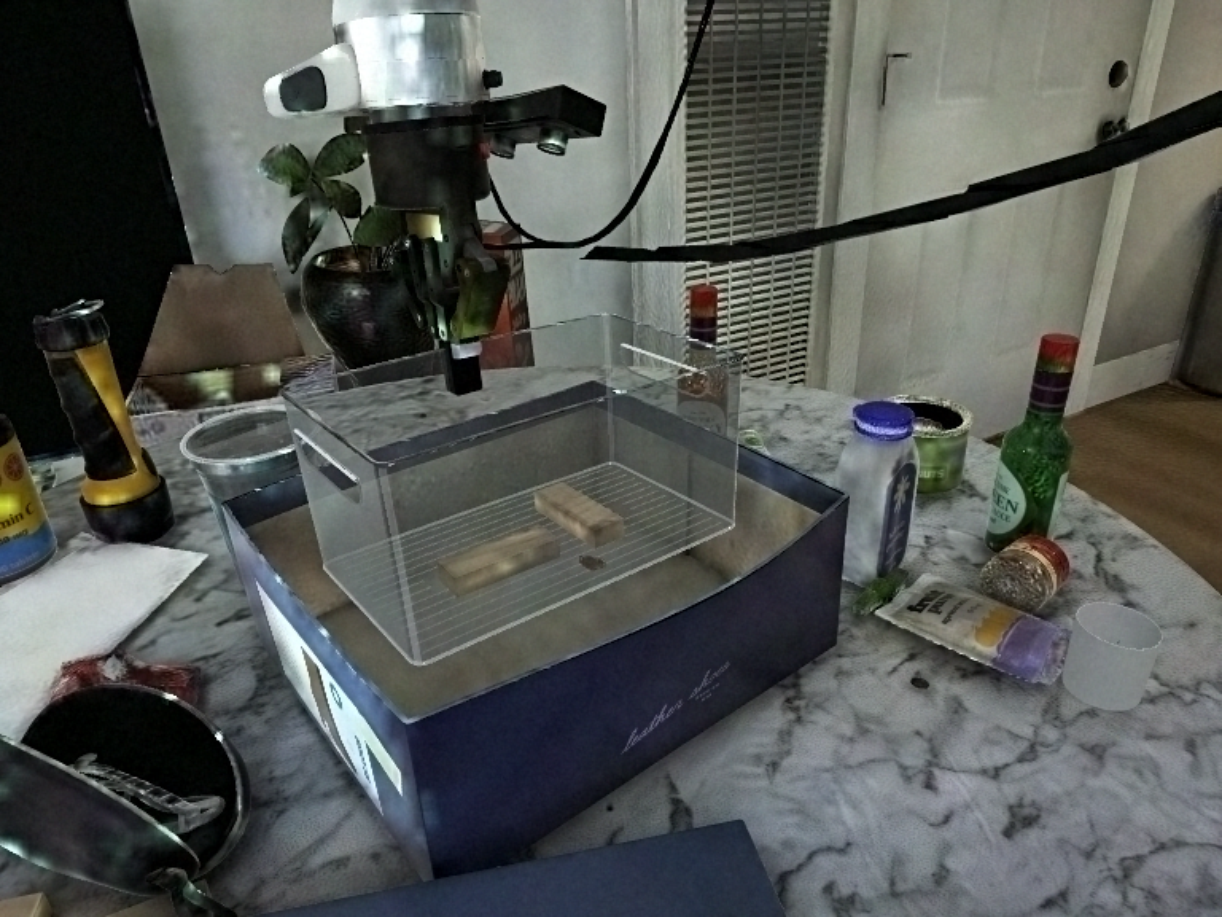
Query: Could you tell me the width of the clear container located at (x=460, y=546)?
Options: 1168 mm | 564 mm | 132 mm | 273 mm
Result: 273 mm
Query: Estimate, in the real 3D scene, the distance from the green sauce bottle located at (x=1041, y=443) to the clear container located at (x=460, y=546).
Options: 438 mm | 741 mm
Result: 438 mm
